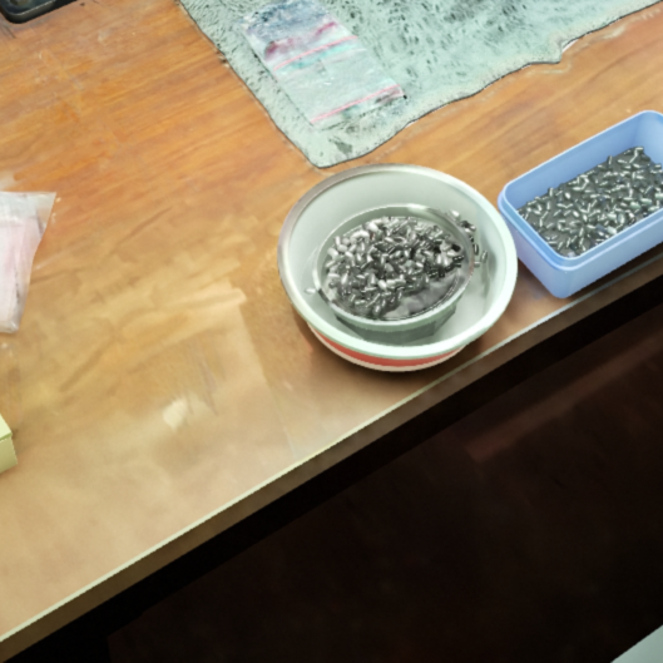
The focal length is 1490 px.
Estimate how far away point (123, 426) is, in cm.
87.8
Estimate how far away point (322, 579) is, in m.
1.637
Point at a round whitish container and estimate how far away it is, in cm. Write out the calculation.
Position in the image: (422, 272)
Edge pixels: (312, 267), (473, 267)
Span in pixels = 473 - 312 = 161 px
Real span: about 10.1 cm
Distance from the camera = focal length * real span / span in pixels = 1490 * 10.1 / 161 = 93.5 cm
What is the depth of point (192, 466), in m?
0.865
